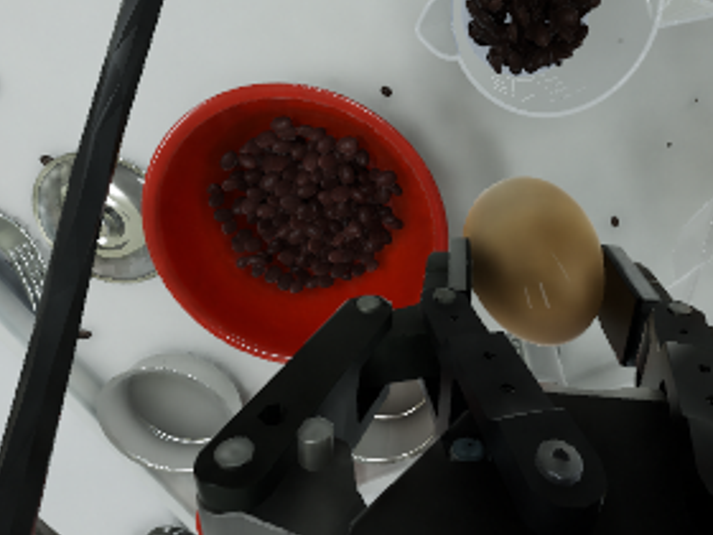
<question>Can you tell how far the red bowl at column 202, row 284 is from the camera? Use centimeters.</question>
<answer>31.5</answer>
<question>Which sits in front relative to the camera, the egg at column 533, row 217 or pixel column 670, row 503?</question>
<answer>pixel column 670, row 503</answer>
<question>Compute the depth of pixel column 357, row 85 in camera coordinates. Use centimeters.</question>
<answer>28.7</answer>
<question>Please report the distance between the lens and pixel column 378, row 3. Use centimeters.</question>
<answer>26.6</answer>
